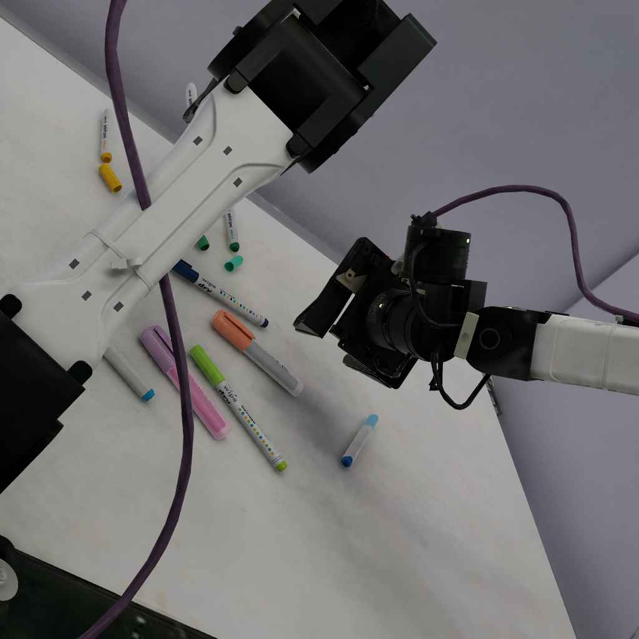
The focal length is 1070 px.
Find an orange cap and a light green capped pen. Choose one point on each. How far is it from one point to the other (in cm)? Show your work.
Orange cap: pixel (243, 333), depth ≈ 109.6 cm
Light green capped pen: pixel (244, 420), depth ≈ 100.7 cm
Gap in the image plane ≈ 8.1 cm
Depth gap = 109.6 − 100.7 = 8.9 cm
Total distance = √(gap in the image plane² + depth gap²) = √(8.1² + 8.9²) = 12.0 cm
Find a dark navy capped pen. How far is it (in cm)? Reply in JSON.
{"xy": [229, 299], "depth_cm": 113.8}
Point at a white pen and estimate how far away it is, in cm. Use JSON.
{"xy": [351, 455], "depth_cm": 110.9}
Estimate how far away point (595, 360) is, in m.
0.86
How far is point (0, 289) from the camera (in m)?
0.87
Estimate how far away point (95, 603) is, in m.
0.72
